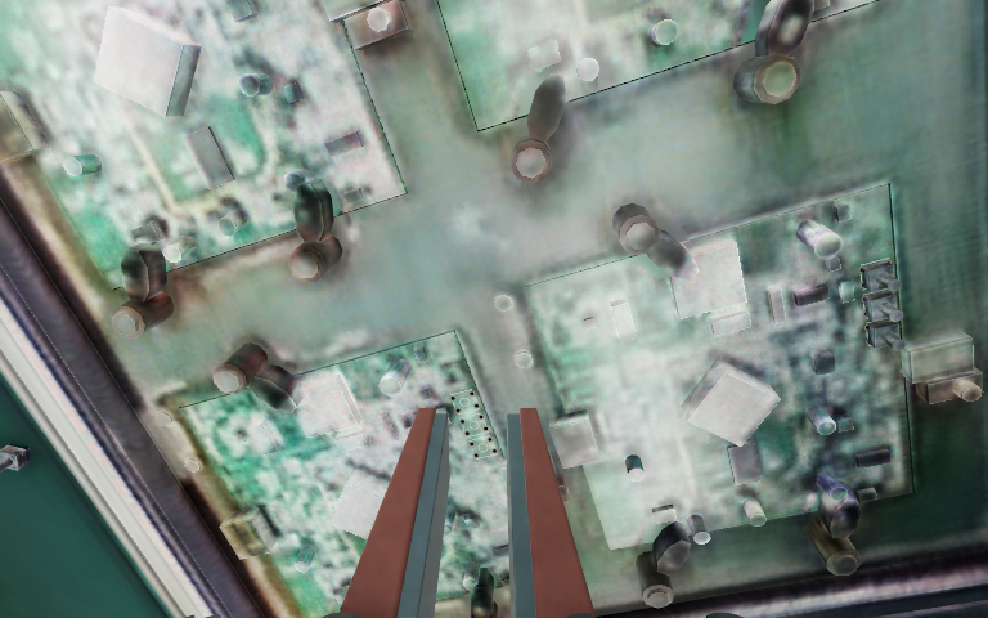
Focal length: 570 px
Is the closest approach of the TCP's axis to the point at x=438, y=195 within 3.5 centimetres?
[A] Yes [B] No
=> [B] No
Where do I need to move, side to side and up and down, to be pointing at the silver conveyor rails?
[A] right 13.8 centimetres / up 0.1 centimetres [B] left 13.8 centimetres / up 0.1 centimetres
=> [B] left 13.8 centimetres / up 0.1 centimetres
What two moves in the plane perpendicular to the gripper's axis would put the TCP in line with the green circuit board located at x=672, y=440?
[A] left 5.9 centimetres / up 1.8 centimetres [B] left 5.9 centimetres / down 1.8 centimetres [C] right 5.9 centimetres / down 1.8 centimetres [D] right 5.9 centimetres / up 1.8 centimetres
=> [C] right 5.9 centimetres / down 1.8 centimetres
